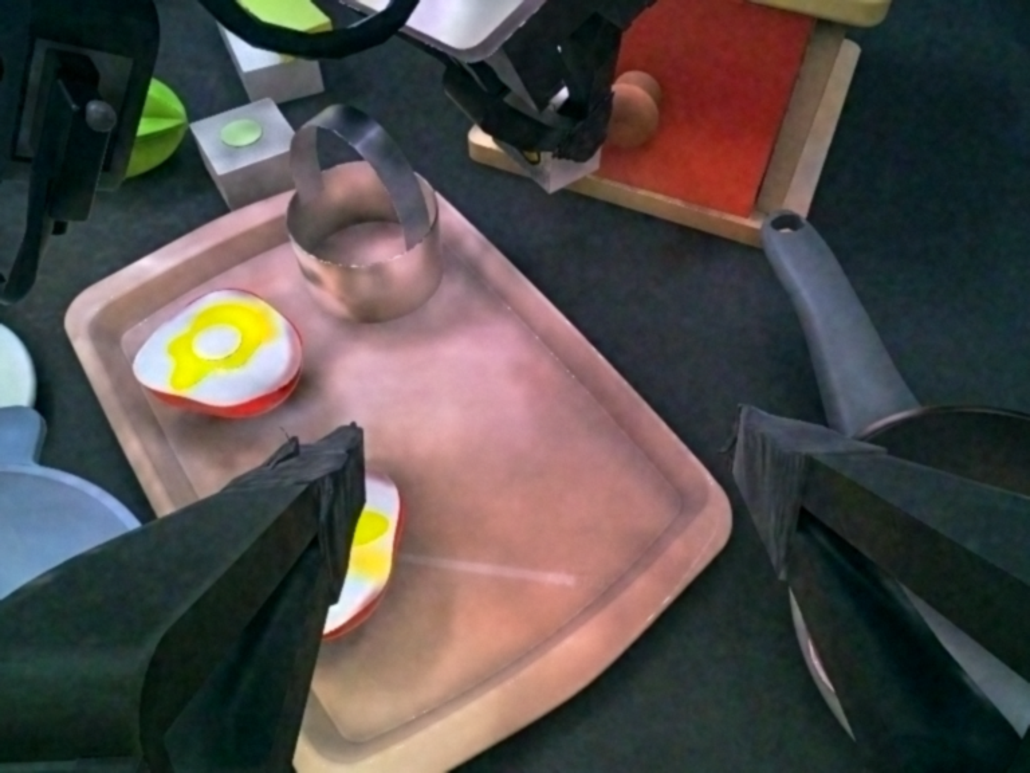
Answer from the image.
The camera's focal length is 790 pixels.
required jaw opening for the halved red toy located at (235, 375) (cm) = 5
width (the metal ring located at (417, 212)) (cm) = 6
